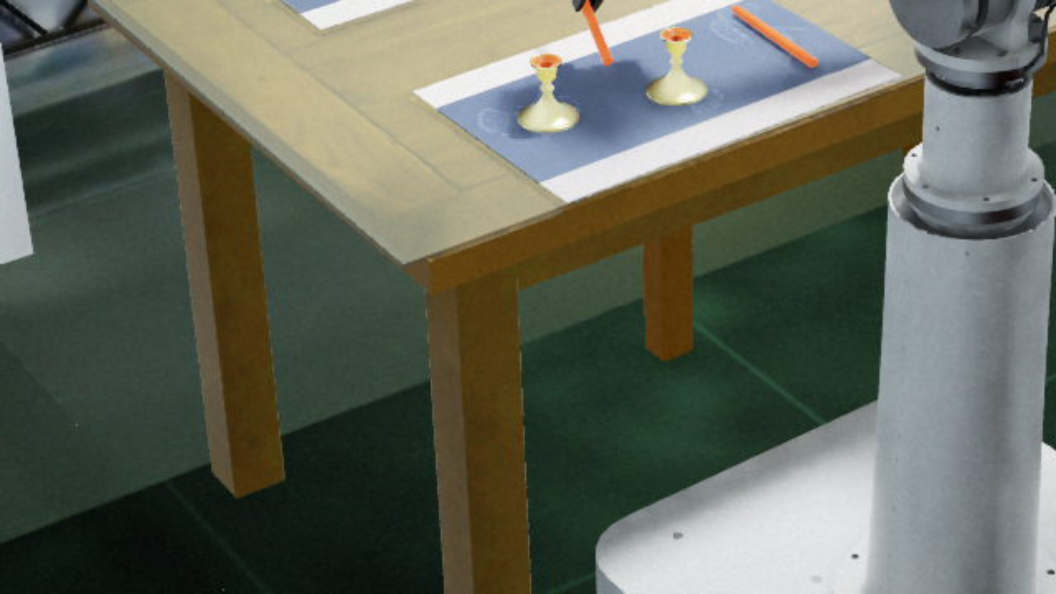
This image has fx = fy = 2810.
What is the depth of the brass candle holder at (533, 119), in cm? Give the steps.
Actual size ≈ 8.7 cm
Edge pixels: (548, 52), (548, 133)
Size in pixels = 133 - 52 = 81 px
Distance = focal length × actual size / size in pixels = 2810 × 8.7 / 81 = 301.8 cm
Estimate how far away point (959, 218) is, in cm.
267.7
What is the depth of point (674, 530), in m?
3.12
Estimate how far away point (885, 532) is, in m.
2.91
